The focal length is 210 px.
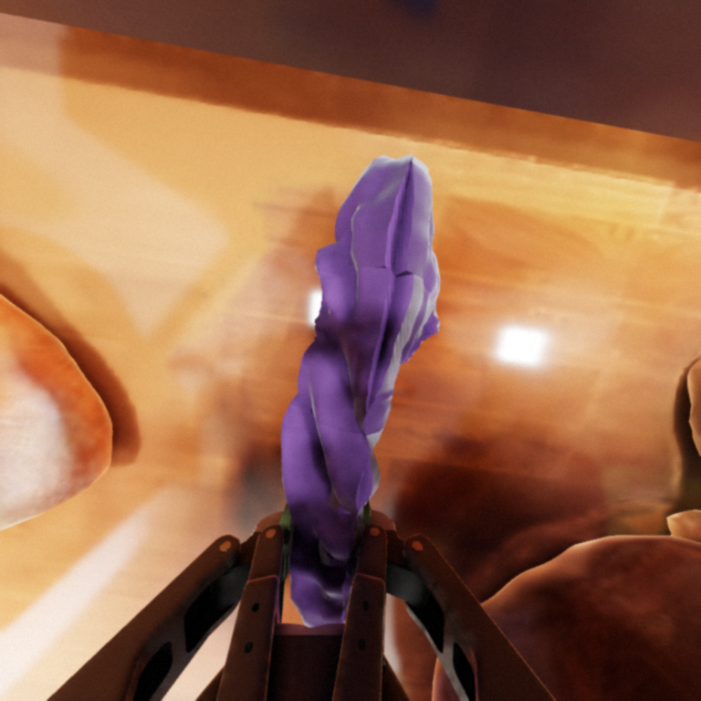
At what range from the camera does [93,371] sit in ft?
0.537

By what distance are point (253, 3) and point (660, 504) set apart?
423 mm

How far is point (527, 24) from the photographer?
7.7 centimetres

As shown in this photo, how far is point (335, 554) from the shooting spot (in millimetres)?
95

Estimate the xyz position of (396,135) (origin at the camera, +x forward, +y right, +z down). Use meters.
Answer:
(0.135, 0.030, -0.140)

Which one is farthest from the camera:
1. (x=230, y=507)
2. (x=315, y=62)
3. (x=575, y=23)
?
(x=230, y=507)

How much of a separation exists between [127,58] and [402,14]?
0.175m

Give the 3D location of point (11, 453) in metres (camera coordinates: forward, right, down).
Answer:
(0.113, -0.185, 0.056)

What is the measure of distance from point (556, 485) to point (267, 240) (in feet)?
1.003

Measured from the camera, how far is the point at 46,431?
12.3cm

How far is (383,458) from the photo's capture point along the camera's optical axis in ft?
0.573

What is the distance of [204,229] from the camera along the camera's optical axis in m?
0.145

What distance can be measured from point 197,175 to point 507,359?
0.844 feet

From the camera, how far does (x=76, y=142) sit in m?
0.137

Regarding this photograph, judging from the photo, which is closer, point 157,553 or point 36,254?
point 36,254

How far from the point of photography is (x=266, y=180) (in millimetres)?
140

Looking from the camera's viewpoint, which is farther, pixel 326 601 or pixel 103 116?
pixel 103 116

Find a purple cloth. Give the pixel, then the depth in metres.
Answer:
[381, 210], 0.082 metres
